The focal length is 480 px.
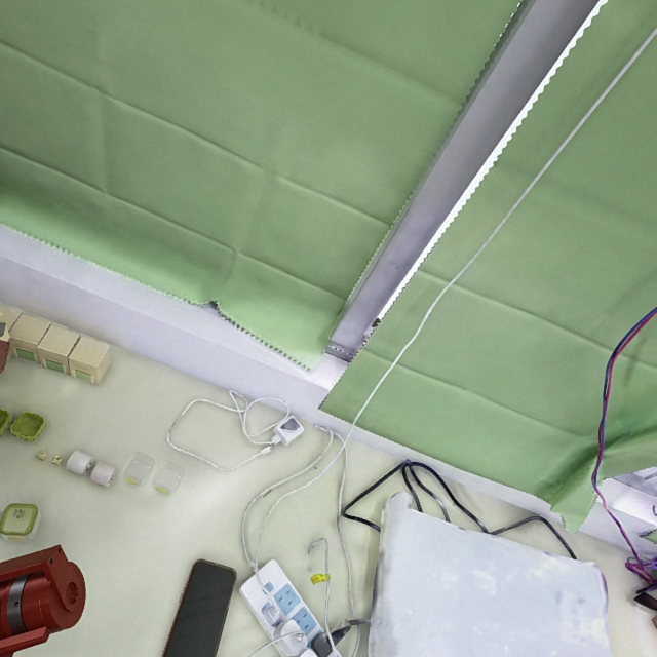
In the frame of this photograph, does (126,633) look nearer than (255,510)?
Yes

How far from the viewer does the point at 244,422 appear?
0.904 metres

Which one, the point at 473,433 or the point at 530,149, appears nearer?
the point at 530,149

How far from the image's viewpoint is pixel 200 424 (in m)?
0.896

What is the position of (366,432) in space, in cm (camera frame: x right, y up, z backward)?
(7.7, -20.8, -95.3)

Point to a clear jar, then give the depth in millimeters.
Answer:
(170, 482), 817 millimeters

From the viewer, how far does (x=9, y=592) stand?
0.464 metres

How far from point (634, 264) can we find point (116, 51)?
729mm

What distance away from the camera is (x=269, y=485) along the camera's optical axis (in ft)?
2.871

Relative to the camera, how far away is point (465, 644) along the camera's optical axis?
2.616 ft

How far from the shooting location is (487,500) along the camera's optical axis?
1.015 meters

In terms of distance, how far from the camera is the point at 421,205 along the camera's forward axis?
25.88 inches

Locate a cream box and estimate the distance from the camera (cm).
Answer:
(32, 329), 81.9 cm

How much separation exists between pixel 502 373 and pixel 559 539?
47.9 cm

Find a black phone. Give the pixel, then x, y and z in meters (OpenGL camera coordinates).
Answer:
(201, 624), at (-0.188, -0.438, -0.707)

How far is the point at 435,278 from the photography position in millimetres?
683

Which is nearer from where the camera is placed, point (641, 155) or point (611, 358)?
point (641, 155)

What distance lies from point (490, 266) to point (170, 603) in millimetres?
682

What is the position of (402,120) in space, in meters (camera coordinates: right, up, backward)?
(0.095, 0.264, -0.608)

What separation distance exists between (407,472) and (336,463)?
15.6 centimetres
